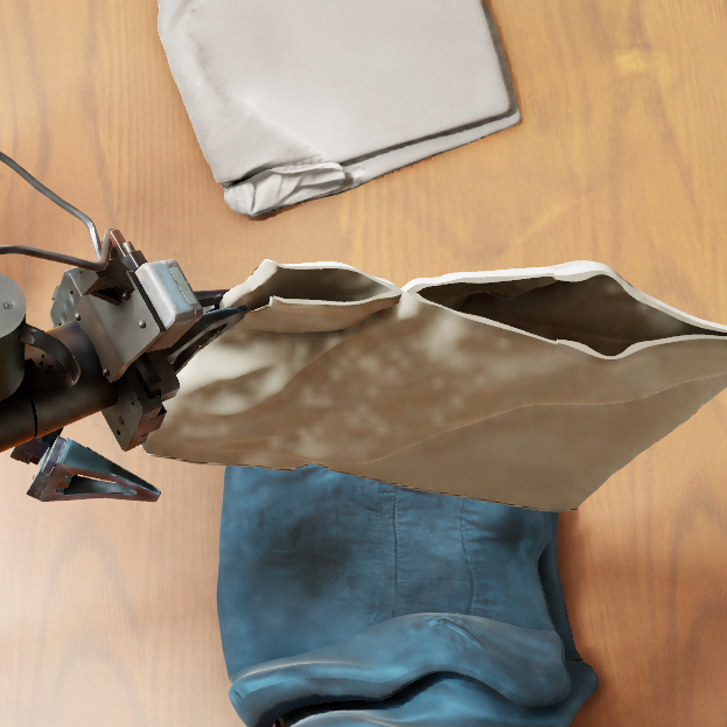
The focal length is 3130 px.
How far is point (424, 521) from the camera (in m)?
2.294
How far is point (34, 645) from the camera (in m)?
2.308
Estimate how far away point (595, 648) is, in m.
2.296
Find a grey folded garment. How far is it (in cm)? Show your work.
Position in the image: (375, 60)
Opposite edges: (177, 87), (492, 15)
Apparent size = sqrt((492 - 177)^2 + (87 - 15)^2) = 323 px
Real size ≈ 26.9 cm
Depth = focal length * real size / apparent size = 3130 * 26.9 / 323 = 260.7 cm
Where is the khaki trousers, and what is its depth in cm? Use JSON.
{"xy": [364, 393], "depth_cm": 199.6}
